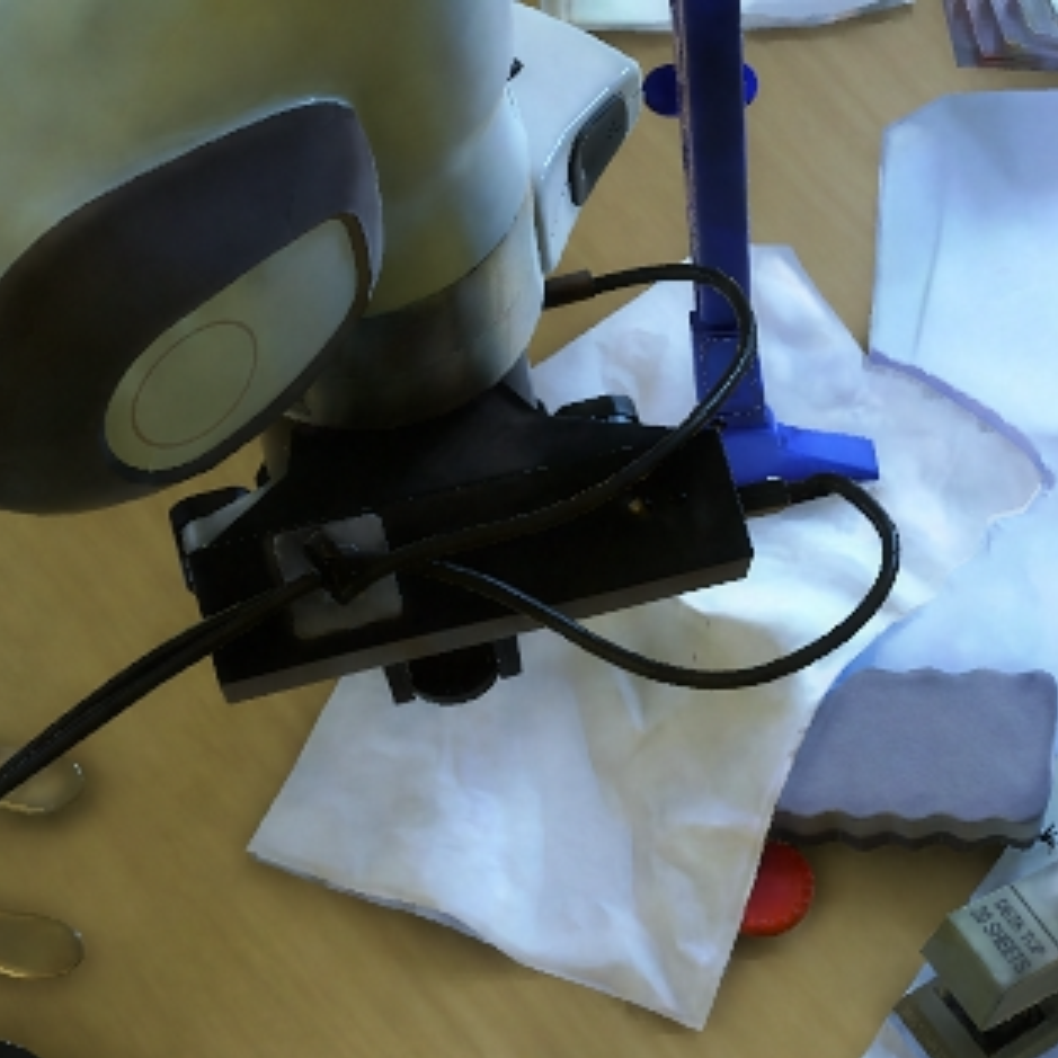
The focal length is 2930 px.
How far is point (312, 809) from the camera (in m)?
0.962
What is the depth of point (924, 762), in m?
0.944
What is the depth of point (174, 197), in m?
0.586
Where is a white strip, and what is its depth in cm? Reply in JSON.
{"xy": [1019, 197], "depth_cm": 106.8}
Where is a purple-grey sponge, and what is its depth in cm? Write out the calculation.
Location: (904, 752)
Opposite edges: (912, 669), (912, 850)
Size in pixels = 850 - 669 = 181 px
Real size ≈ 6.0 cm
Depth = focal length * real size / size in pixels = 2930 * 6.0 / 181 = 97.1 cm
